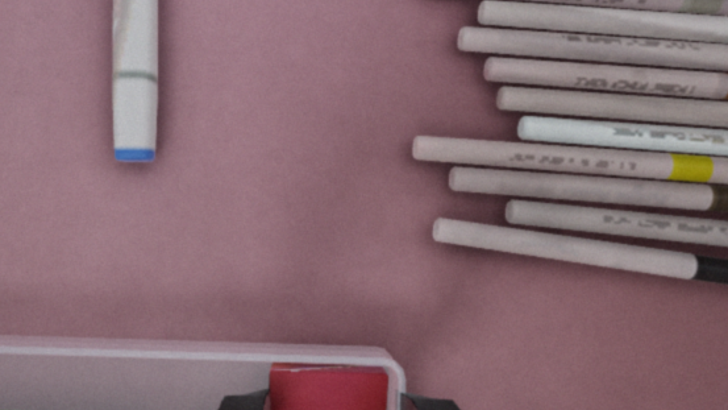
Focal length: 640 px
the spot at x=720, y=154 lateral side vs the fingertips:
Right.
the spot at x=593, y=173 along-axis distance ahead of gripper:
6 millimeters.
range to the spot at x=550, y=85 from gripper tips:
136 millimeters.
